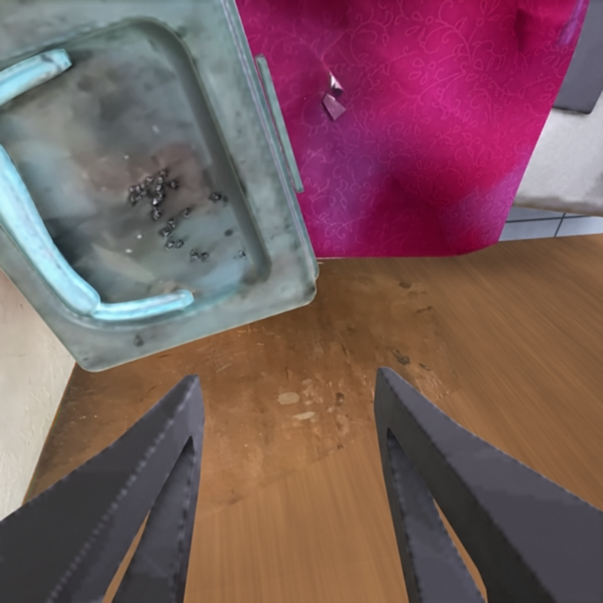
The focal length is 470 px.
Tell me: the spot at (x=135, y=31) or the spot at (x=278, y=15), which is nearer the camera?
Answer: spot at (x=135, y=31)
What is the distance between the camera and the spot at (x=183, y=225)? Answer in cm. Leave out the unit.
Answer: 18.2
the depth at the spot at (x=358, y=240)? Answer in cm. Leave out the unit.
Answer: 31.6
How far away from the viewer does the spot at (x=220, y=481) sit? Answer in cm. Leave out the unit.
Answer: 44.3
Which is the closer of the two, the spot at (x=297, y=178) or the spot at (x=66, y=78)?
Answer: spot at (x=66, y=78)
